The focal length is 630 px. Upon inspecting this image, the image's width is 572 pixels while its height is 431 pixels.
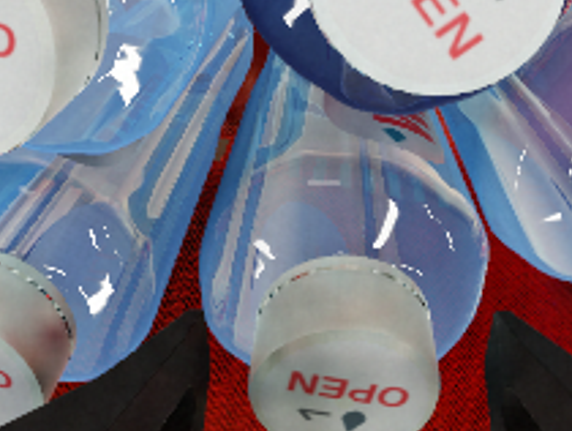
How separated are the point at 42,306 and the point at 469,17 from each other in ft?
0.288

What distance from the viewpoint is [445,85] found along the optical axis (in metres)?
0.072

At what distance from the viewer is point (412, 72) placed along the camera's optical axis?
71mm

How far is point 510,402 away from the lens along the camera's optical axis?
0.337 feet

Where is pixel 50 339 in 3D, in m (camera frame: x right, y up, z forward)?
(-0.043, -0.023, 0.109)

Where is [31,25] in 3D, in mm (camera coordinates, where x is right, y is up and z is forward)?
(-31, 23, 71)

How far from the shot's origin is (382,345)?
92 millimetres

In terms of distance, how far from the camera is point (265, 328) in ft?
0.335

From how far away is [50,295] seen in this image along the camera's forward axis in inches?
4.46

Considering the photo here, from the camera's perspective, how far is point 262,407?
101mm

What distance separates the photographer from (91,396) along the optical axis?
0.250 ft

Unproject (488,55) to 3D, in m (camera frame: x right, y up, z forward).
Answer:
(0.024, 0.018, 0.069)

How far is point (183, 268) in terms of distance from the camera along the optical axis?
0.236 meters

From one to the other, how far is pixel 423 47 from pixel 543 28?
1.5 cm
